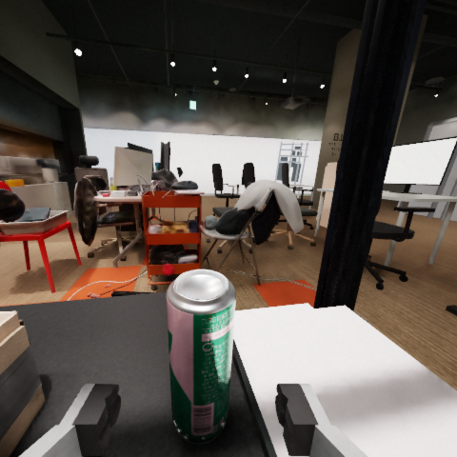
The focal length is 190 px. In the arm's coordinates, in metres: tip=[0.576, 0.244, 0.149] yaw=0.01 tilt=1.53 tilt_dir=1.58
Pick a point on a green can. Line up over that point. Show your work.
Green can: at (188, 316)
Spot straight below the gripper: below the image
Offset right in the image ≈ -0.009 m
Offset up in the image ≈ 0.034 m
Image right, in the arm's axes = (cos(yaw), sin(yaw)) = (cos(0.01), sin(0.01)) = (1.000, 0.010)
Image up, in the arm's axes = (-sin(yaw), cos(yaw)) = (-0.010, 1.000)
Move = offset right · image right + offset up · image up = -0.009 · (1.000, 0.010) + 0.034 · (-0.010, 1.000) = (-0.009, 0.034) m
Goal = tip + move = (0.576, 0.244) + (-0.009, 0.034) = (0.567, 0.278) m
Distance to move = √((-0.009)² + 0.034²) = 0.035 m
Lined up before the move (within 0.02 m)? 0.035 ≥ 0.02, so no
